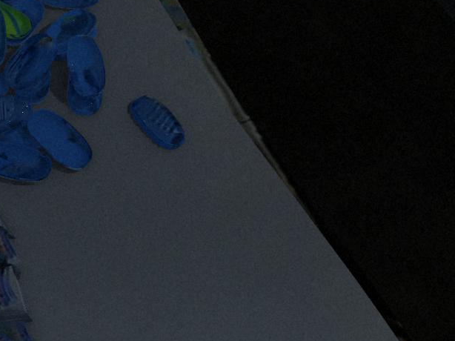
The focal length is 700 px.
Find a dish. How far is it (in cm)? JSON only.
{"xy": [161, 127], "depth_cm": 114.1}
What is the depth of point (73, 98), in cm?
114.6
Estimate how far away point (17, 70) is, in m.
1.123
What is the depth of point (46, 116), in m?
1.097
